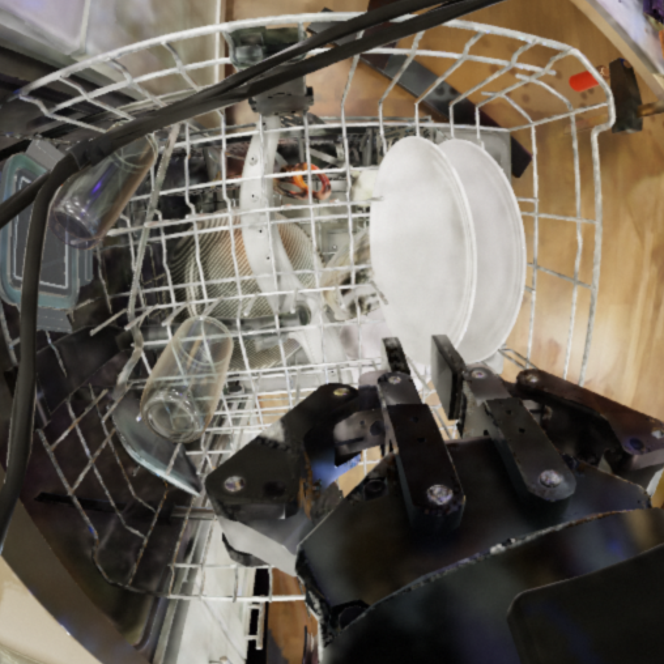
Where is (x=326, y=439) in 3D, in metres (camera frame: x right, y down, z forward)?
(-0.002, 0.031, 0.107)

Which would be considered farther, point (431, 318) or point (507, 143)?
point (507, 143)

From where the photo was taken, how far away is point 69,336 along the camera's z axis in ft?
1.219

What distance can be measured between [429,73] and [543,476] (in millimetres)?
980

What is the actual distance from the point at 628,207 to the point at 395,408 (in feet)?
4.450

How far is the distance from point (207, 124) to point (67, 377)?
523 millimetres

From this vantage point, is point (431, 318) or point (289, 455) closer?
point (289, 455)

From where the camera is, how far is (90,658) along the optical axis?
6.95 inches

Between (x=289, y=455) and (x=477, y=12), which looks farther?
(x=477, y=12)

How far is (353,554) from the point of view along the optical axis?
0.065m

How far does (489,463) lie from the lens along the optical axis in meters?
0.085

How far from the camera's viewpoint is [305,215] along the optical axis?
0.785 metres

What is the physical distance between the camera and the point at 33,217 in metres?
0.068

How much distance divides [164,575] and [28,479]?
417 mm

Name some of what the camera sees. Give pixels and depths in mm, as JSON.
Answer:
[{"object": "clear glass", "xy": [167, 407], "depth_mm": 288}]

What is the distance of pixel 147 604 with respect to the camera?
1.139 feet

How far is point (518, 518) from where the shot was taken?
6.7cm

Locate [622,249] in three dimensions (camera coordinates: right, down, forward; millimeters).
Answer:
(969, -283, 1001)
